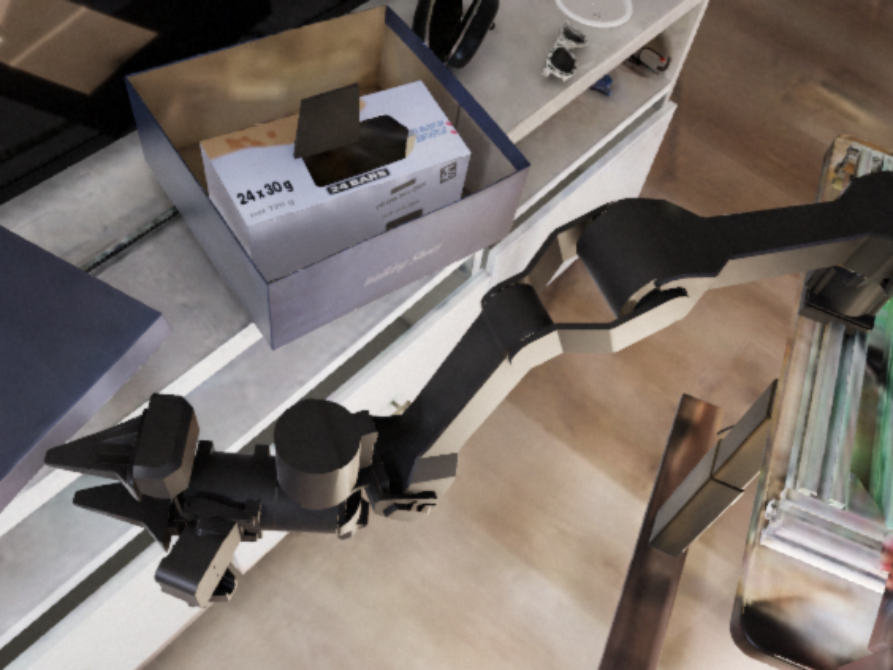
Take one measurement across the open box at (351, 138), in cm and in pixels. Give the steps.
Physical size ~ 33.0 cm
Edge pixels: (184, 220), (462, 85)
Size in the image = sqrt((462 - 184)**2 + (220 - 85)**2) = 309 px
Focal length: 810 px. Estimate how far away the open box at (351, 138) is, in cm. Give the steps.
Distance from the camera = focal length * physical size / size in the image = 810 * 33.0 / 309 = 86.5 cm
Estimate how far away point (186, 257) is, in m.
0.85
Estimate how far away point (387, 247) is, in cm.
79.0
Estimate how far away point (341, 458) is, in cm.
53.2
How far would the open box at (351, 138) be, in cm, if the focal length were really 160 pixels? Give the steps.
Distance from the camera = focal length * physical size / size in the image = 160 * 33.0 / 309 = 17.1 cm
